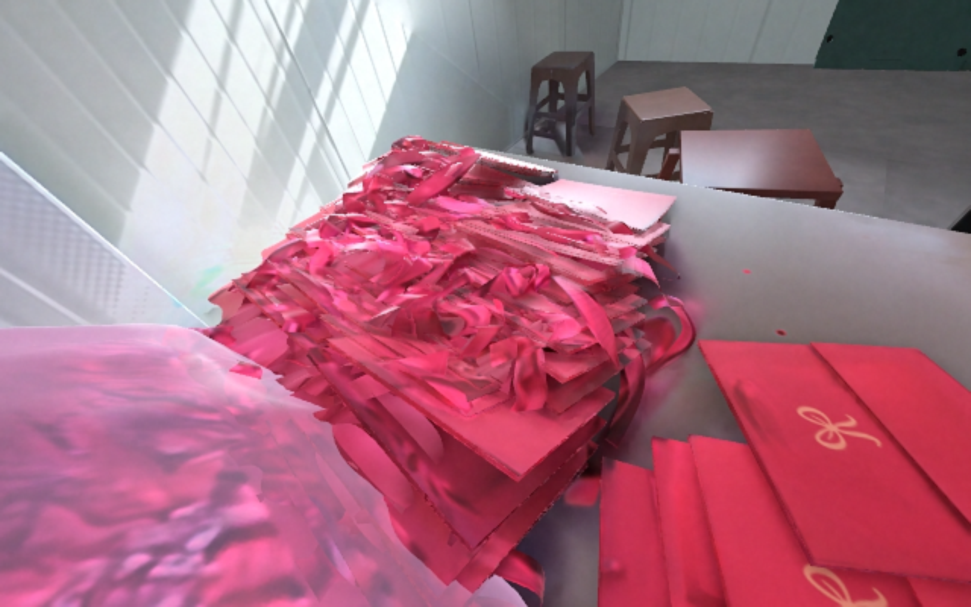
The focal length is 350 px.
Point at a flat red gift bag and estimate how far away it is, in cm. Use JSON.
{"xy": [678, 481], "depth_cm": 18.8}
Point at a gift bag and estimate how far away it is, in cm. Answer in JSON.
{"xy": [627, 581], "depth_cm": 15.8}
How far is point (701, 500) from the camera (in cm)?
18.1
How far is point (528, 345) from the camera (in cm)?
19.6
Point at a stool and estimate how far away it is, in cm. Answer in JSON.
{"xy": [568, 72], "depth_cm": 181.6}
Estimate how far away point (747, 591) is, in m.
0.149
